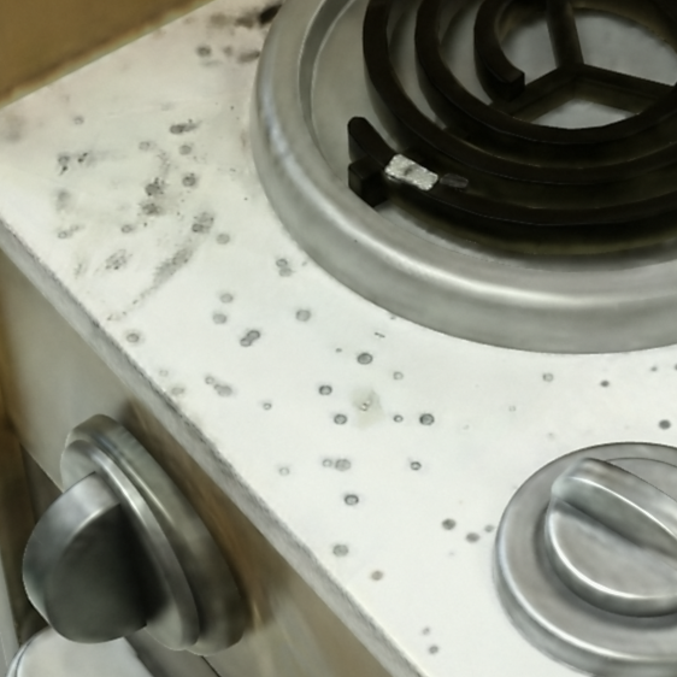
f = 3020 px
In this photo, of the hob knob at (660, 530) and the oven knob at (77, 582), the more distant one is the oven knob.
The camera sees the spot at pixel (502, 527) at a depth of 56.0cm.
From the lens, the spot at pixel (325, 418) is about 58.7cm away.
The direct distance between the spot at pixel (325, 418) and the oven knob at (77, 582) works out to 7.2cm.
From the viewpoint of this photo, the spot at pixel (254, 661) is 63.9cm away.
